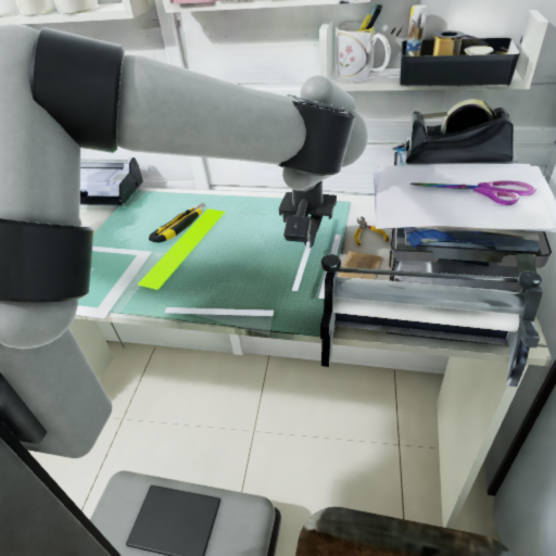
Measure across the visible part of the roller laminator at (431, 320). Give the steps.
Actual span ≈ 30.9 cm
Endpoints: (323, 312), (536, 329)
Span in the image = √((536 − 323)² + (329 − 312)²) = 214 px
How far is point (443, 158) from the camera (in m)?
0.89
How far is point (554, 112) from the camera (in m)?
0.98
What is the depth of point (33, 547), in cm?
55.2
